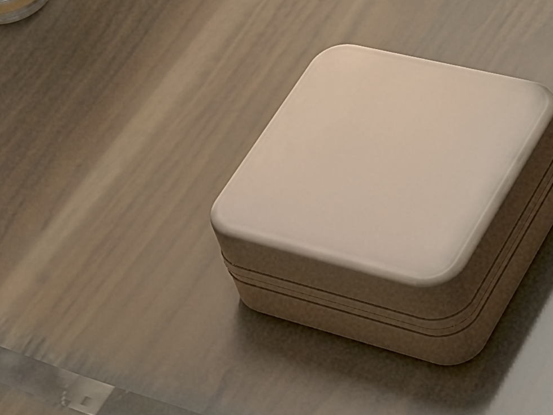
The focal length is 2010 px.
Input: What width must the gripper clear to close on the pink jewelry box?
Output: 11.0 centimeters
